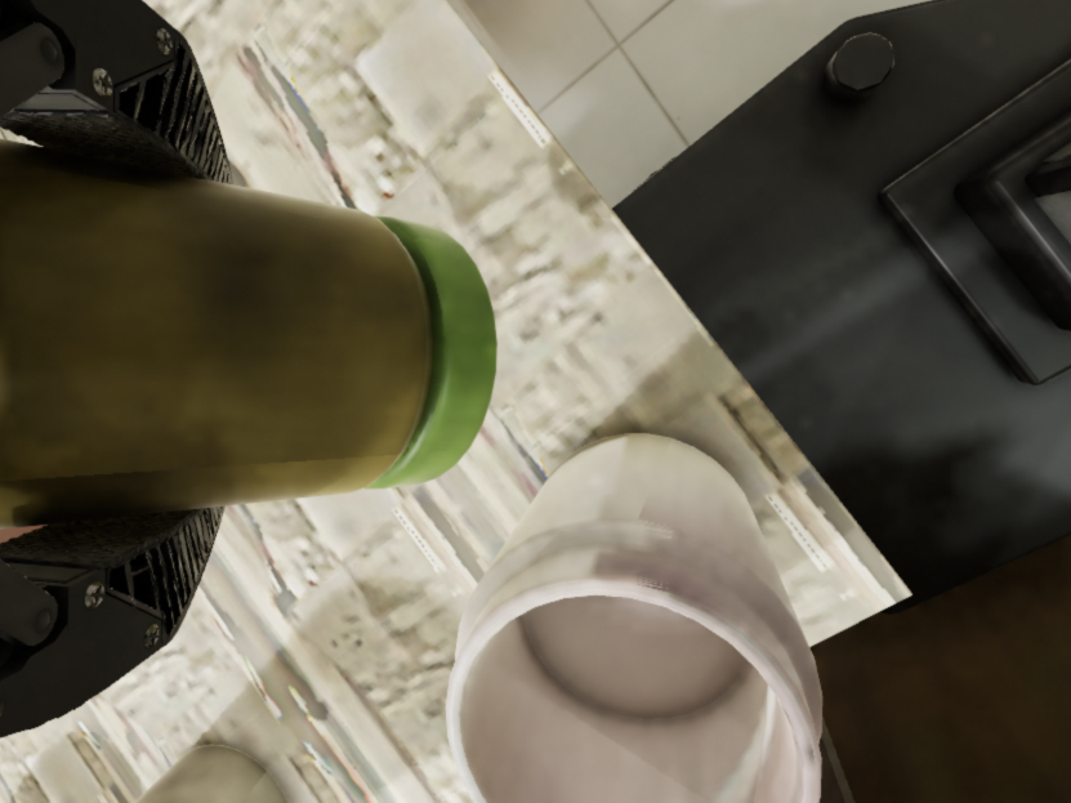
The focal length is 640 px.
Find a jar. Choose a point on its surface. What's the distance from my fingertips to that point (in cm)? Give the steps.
Where the fingertips would meet: pixel (232, 347), depth ≈ 19.8 cm
Jar: pixel (236, 302), depth ≈ 13.1 cm
Forward = object depth - fingertip depth = 13.1 - 19.8 = -6.7 cm
Right of the fingertips ≈ 2.5 cm
Down from the fingertips ≈ -0.5 cm
Total distance = √(forward² + right² + down²) = √((-6.7)² + 2.5² + (-0.5)²) = 7.2 cm
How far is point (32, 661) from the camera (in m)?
0.104
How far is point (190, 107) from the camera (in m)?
0.144
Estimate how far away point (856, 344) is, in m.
0.712
